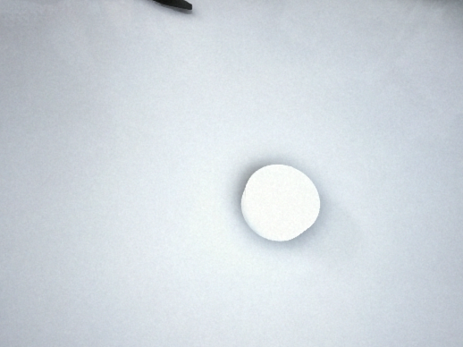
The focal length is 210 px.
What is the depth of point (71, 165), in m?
0.094
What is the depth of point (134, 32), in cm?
14.0
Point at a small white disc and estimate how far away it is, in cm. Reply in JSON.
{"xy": [277, 198], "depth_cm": 7.7}
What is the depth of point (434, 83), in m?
0.126
